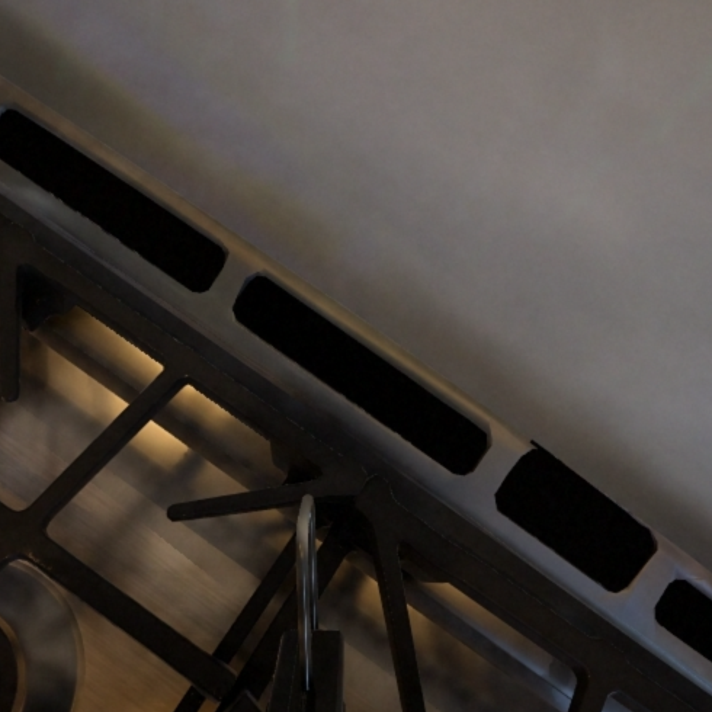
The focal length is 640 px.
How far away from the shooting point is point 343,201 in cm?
30.7

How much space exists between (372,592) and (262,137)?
0.803ft

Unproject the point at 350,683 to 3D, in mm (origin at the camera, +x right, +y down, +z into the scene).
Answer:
(-3, 169, 329)

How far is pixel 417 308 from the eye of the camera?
1.107 feet

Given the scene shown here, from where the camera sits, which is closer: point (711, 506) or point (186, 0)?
point (186, 0)

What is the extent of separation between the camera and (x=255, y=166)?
1.064ft

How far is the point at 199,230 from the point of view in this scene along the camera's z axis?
0.984ft

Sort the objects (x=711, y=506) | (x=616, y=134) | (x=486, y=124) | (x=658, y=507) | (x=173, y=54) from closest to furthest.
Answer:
(x=616, y=134) → (x=486, y=124) → (x=173, y=54) → (x=711, y=506) → (x=658, y=507)

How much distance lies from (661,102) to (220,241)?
0.19 m

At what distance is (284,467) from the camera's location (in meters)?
0.32

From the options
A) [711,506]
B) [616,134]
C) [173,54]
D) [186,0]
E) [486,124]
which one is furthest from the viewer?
[711,506]

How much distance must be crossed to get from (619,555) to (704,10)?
223mm

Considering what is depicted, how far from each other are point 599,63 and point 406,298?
0.524 ft

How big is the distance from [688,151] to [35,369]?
13.27 inches

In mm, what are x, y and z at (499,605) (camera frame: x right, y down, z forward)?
(65, 112, 287)

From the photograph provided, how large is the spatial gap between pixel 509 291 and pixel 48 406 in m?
0.26

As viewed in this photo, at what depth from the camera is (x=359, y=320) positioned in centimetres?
29.5

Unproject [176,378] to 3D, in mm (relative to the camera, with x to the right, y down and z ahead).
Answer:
(-84, 10, 298)

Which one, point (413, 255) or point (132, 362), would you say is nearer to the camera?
point (413, 255)

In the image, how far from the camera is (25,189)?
31.2cm

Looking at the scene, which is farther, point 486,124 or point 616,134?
point 486,124

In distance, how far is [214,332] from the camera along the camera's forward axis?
0.31 meters

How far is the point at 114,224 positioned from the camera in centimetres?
30.9
